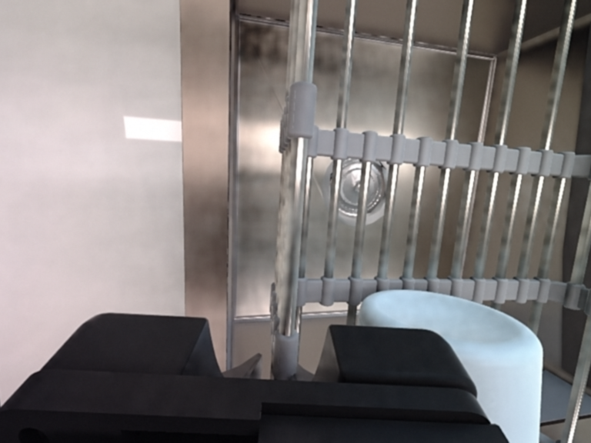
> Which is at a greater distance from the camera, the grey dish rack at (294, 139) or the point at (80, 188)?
the point at (80, 188)
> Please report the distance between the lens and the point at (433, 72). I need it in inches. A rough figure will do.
15 inches
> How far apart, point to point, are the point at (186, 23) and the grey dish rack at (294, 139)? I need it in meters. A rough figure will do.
0.10 meters
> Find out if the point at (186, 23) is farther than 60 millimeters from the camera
yes
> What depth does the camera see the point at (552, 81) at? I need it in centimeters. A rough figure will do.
18 centimeters
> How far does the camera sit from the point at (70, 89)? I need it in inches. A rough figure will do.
5 inches
